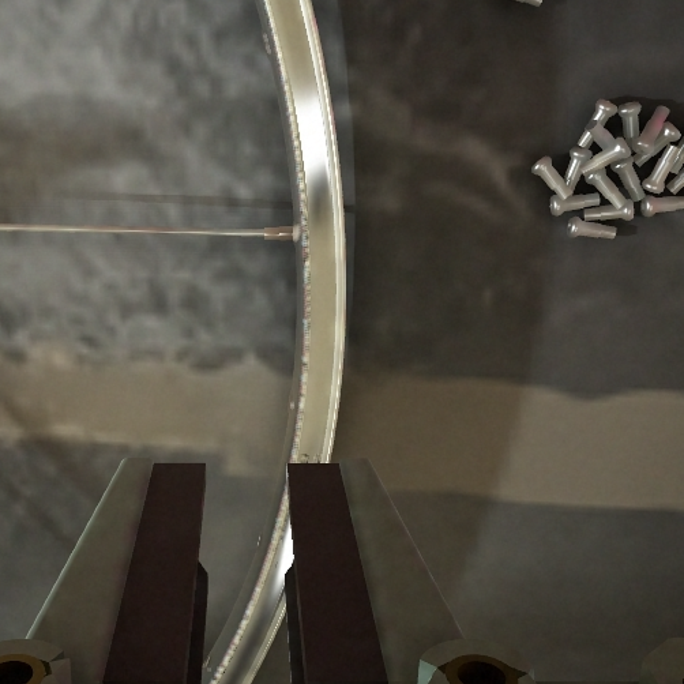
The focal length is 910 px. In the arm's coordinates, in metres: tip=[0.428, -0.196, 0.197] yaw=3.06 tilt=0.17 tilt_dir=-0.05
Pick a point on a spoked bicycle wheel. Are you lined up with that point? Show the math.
Spoked bicycle wheel: pixel (235, 651)
Going straight down, the gripper lands at: (327, 298)
Gap right in the image ≈ -0.028 m
Gap up in the image ≈ -0.125 m
Image right, in the arm's axes = (cos(yaw), sin(yaw)) = (cos(3.06), sin(3.06)) = (-0.997, 0.082)
Image up, in the arm's axes = (-sin(yaw), cos(yaw)) = (-0.082, -0.997)
Move = gap right · image right + gap up · image up = -0.028 · (-0.997, 0.082) + (-0.125) · (-0.082, -0.997) = (0.038, 0.122) m
New position = tip + move = (0.428, -0.196) + (0.038, 0.122) = (0.466, -0.074) m
Length of the move = √(0.038² + 0.122²) = 0.128 m
Lined up (within 0.02 m)? 0.128 ≥ 0.02, so no
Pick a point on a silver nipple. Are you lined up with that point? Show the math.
Silver nipple: pixel (624, 150)
Going straight down, the gripper lands at: (327, 298)
Gap right in the image ≈ 0.080 m
Gap up in the image ≈ 0.041 m
Image right, in the arm's axes = (cos(yaw), sin(yaw)) = (cos(3.06), sin(3.06)) = (-0.997, 0.082)
Image up, in the arm's axes = (-sin(yaw), cos(yaw)) = (-0.082, -0.997)
Move = gap right · image right + gap up · image up = 0.080 · (-0.997, 0.082) + 0.041 · (-0.082, -0.997) = (-0.083, -0.034) m
New position = tip + move = (0.428, -0.196) + (-0.083, -0.034) = (0.345, -0.230) m
Length of the move = √((-0.083)² + (-0.034)²) = 0.090 m
Lined up (within 0.02 m)? 0.090 ≥ 0.02, so no
